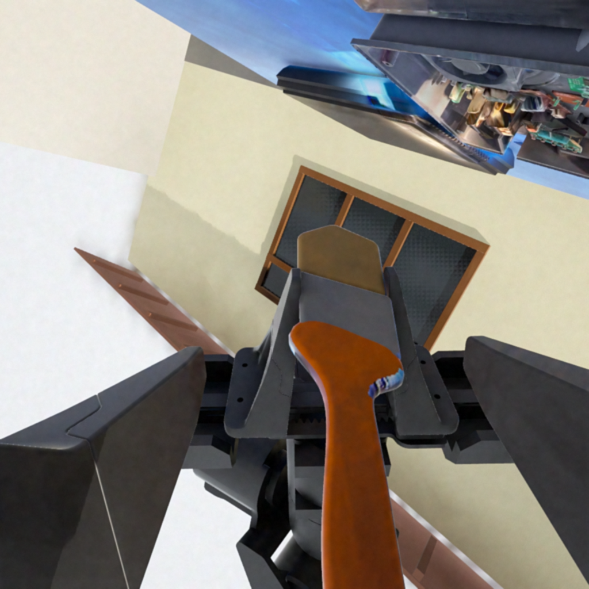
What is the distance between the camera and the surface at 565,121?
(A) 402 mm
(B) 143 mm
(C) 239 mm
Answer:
A
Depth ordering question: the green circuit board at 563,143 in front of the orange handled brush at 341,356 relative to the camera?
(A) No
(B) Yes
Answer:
A
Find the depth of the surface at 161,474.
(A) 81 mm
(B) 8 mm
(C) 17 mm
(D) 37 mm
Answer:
A
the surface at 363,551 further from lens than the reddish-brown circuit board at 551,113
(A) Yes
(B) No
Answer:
B
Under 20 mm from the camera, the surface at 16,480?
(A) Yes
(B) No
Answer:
B
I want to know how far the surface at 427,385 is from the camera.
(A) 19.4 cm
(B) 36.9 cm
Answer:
A
